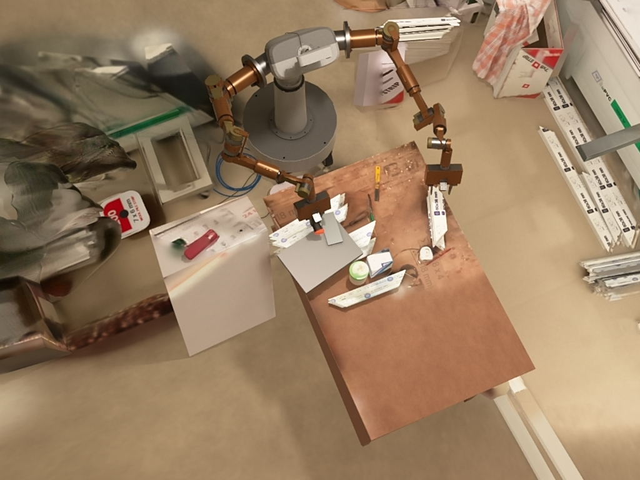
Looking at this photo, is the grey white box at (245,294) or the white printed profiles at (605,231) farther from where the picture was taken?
the white printed profiles
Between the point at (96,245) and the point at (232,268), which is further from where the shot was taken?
the point at (96,245)
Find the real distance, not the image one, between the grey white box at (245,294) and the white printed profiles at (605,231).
216 cm
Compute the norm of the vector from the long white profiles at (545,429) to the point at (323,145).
194 cm
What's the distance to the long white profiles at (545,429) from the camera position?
386 cm
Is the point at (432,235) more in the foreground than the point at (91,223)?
yes
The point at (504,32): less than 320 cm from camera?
no
